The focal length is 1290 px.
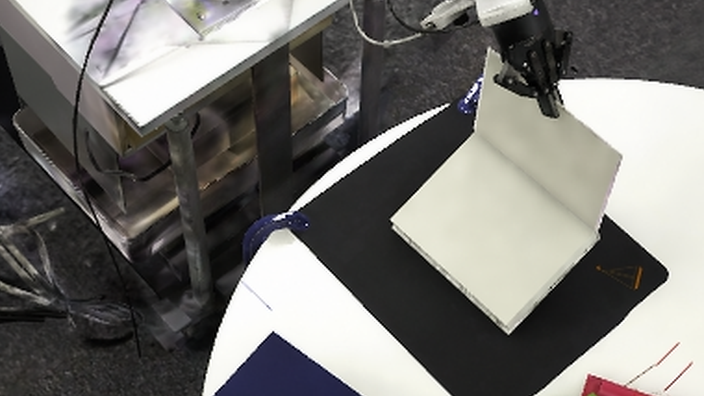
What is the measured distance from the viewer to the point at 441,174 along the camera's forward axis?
6.048ft

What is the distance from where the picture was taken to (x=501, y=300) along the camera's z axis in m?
1.763

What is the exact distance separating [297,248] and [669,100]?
63.9 centimetres

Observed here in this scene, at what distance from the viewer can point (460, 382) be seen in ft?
5.715

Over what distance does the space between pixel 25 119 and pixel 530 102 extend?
1.277m

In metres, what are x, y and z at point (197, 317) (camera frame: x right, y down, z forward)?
(-0.301, 0.233, 2.514)

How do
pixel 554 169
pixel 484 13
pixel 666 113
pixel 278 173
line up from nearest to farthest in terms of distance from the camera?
pixel 484 13 → pixel 554 169 → pixel 666 113 → pixel 278 173

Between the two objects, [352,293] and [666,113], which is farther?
[666,113]

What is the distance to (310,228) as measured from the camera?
6.141 feet

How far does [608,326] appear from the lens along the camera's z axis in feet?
5.882

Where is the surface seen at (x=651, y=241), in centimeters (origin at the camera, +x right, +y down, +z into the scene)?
(43.5, 6.3, 187.4)

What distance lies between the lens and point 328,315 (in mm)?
1797

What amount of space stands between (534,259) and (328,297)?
0.956ft

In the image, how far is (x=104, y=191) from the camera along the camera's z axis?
2535 mm

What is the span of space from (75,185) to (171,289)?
0.282m

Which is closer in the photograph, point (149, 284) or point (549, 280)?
point (549, 280)

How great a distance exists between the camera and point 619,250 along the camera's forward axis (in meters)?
1.861
